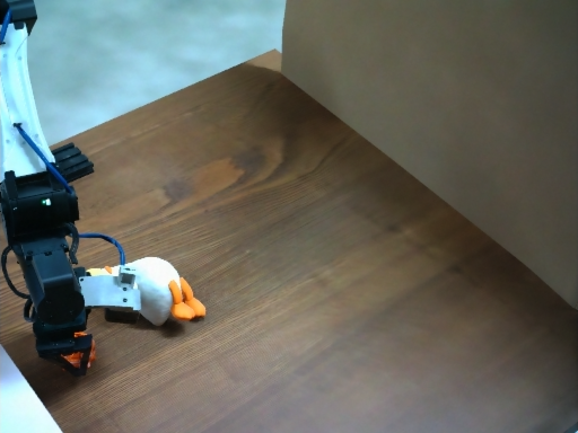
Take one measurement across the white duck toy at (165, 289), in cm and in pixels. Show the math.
Actual span ≈ 8.5 cm
Edges: (156, 257), (174, 316)
Span in pixels = √((174 − 156)² + (316 − 257)²) = 62 px
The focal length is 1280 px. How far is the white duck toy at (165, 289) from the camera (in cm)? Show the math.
Depth = focal length × actual span / span in pixels = 1280 × 8.5 / 62 = 175.5 cm
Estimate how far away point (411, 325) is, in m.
1.758
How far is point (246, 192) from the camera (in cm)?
193.7
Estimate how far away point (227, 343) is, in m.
1.714
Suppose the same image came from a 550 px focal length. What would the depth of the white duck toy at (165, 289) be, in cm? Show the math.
Depth = focal length × actual span / span in pixels = 550 × 8.5 / 62 = 75.4 cm
